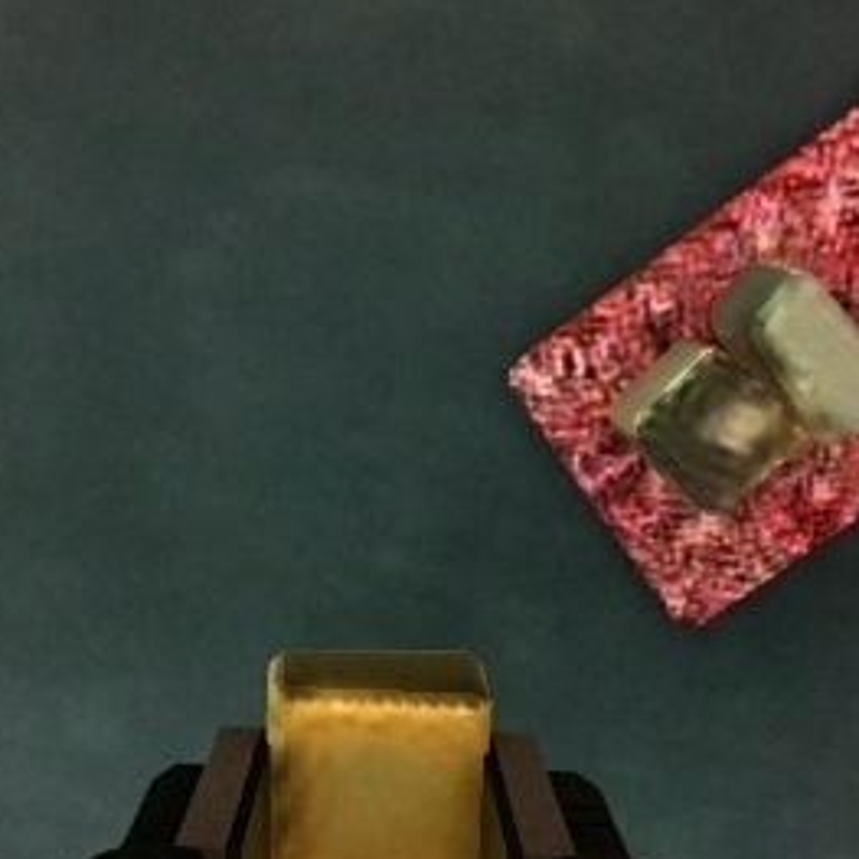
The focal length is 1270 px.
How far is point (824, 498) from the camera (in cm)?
21.4
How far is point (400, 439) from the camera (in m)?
0.21
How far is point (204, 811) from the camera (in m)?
0.13
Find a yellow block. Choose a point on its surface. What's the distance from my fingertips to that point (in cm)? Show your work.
Where the fingertips would meet: at (375, 825), depth ≈ 15.4 cm
Yellow block: at (400, 801), depth ≈ 14.7 cm
Forward = object depth − fingertip depth = 14.7 − 15.4 = -0.7 cm
Right of the fingertips ≈ 0.3 cm
Down from the fingertips ≈ -0.4 cm
Distance = √(forward² + right² + down²) = √((-0.7)² + 0.3² + (-0.4)²) = 0.9 cm
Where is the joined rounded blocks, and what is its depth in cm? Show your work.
Location: (782, 383)
Opposite edges: (666, 479), (845, 313)
Span in the image = √((845 − 666)² + (479 − 313)²) = 244 px
Actual span ≈ 3.4 cm
Distance from the camera = focal length × actual span / span in the image = 1270 × 3.4 / 244 = 17.7 cm
